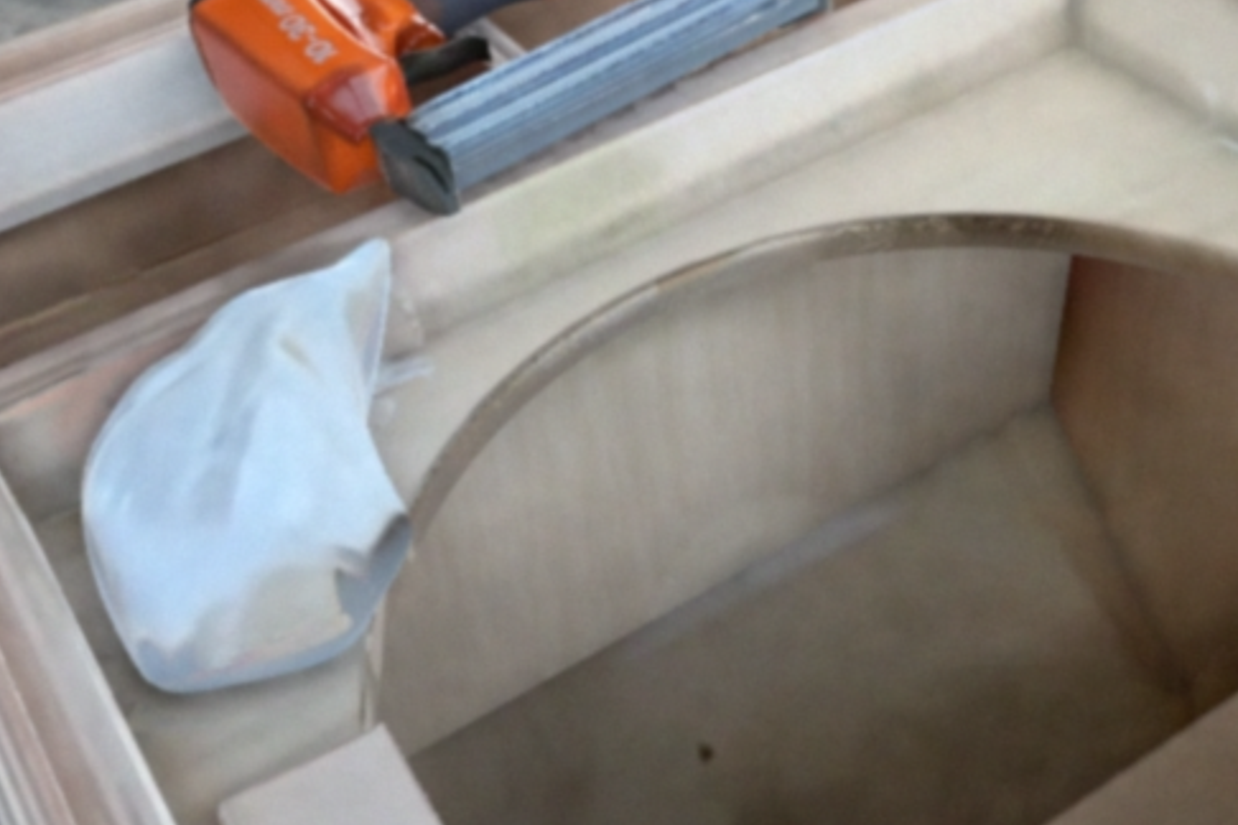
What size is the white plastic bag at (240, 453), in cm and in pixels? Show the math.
Physical size ~ 13.3 cm
Edge pixels: (228, 303), (260, 679)
Apparent size = sqrt((260 - 228)**2 + (679 - 303)**2) = 377 px
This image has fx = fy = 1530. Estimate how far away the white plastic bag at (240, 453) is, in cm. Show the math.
Distance from the camera = focal length * physical size / apparent size = 1530 * 13.3 / 377 = 54.0 cm
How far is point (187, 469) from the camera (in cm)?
49.8
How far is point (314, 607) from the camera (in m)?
0.48
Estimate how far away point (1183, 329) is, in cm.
78.4
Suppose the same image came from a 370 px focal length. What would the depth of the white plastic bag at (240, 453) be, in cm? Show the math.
Distance from the camera = focal length * physical size / apparent size = 370 * 13.3 / 377 = 13.1 cm
